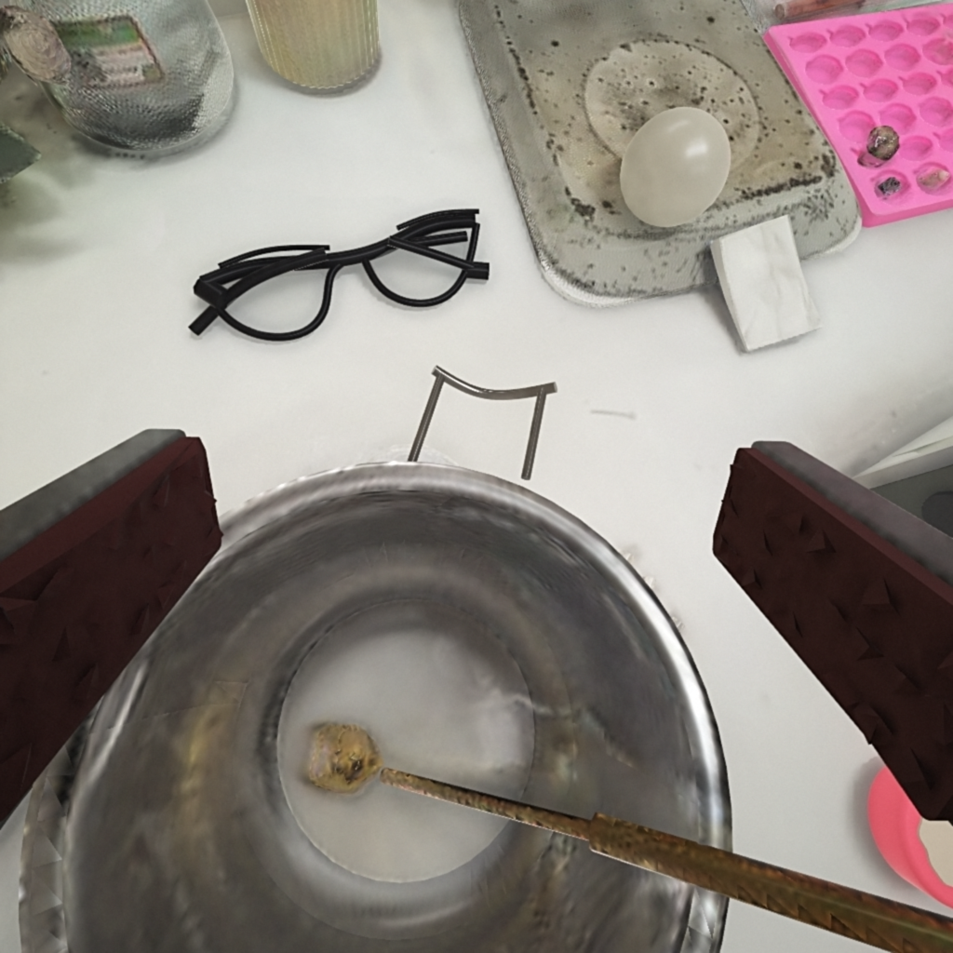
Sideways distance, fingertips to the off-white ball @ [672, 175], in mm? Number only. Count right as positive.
87
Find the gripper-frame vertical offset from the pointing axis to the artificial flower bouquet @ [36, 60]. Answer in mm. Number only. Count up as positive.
96
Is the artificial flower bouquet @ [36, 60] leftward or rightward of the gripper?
left
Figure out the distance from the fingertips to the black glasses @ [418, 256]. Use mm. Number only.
213
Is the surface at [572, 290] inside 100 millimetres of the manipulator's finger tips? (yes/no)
No
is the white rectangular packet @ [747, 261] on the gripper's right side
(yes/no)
Yes
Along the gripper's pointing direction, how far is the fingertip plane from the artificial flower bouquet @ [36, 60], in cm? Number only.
18.9
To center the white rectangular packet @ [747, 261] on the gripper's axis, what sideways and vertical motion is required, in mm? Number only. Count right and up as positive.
[139, 23]
